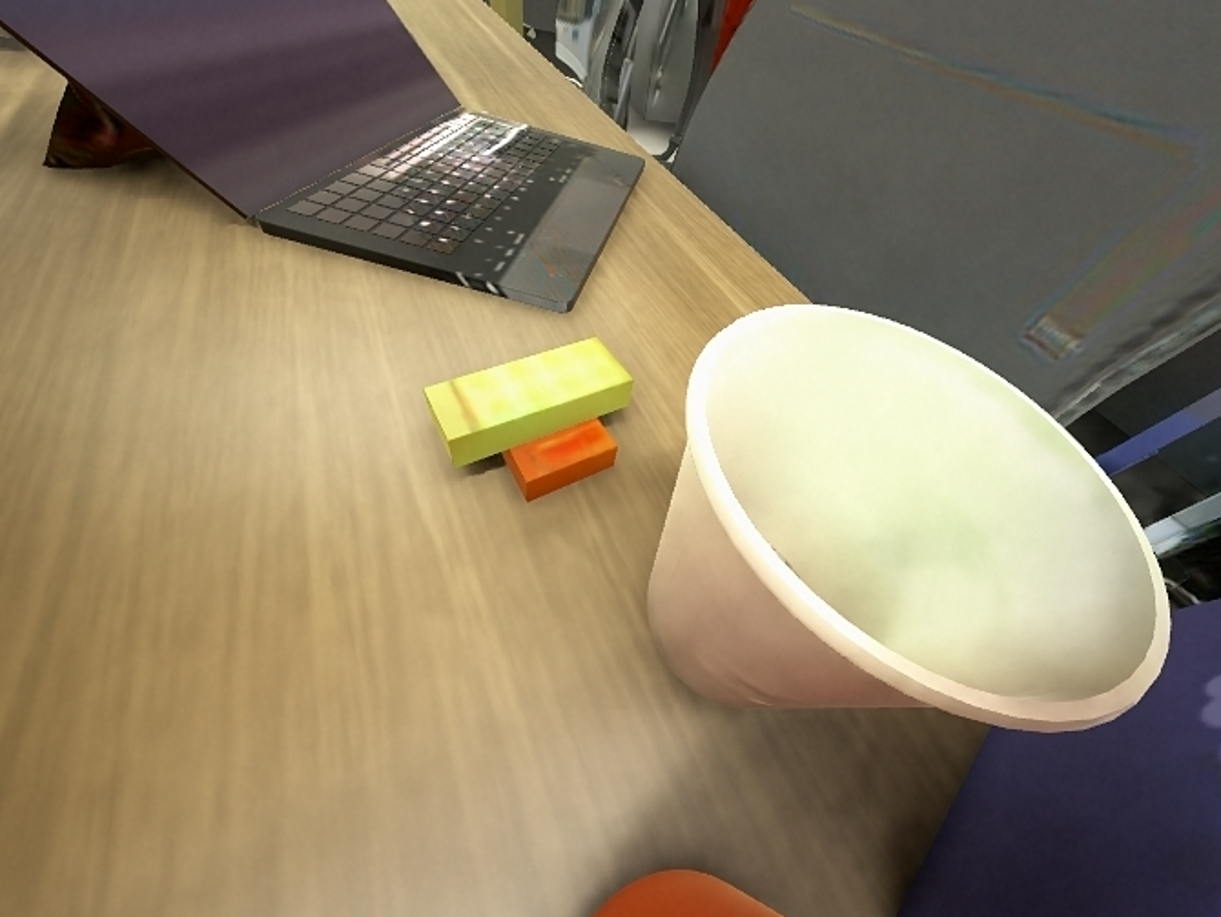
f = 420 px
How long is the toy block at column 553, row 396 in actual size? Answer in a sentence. In real life, the toy block at column 553, row 396 is about 82 millimeters long.
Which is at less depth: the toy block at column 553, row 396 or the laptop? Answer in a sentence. Measured from the camera, the closer of the toy block at column 553, row 396 and the laptop is the toy block.
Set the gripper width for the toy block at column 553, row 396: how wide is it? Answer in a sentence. The breadth of the toy block at column 553, row 396 is about 35 millimeters.
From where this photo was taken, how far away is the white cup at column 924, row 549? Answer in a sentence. From the look of it, the white cup at column 924, row 549 is 127 millimeters from the camera.
